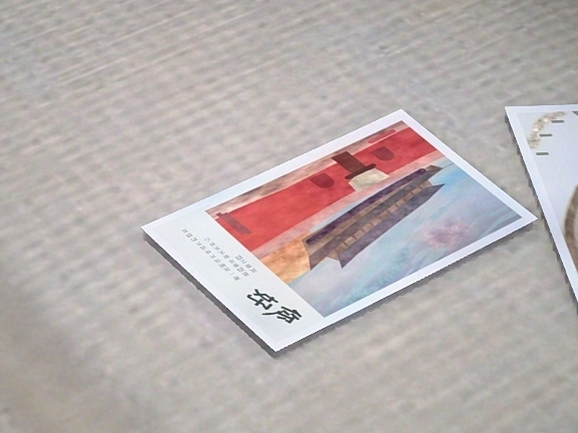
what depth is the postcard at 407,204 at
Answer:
Around 71.9 centimeters
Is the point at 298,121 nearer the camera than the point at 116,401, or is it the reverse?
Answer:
The point at 116,401
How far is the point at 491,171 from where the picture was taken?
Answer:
Around 74.2 centimeters
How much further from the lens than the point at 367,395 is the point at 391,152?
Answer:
Around 10.5 centimeters
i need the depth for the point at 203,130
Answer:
Around 75.8 centimeters
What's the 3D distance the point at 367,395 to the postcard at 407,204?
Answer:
Around 10.9 centimeters
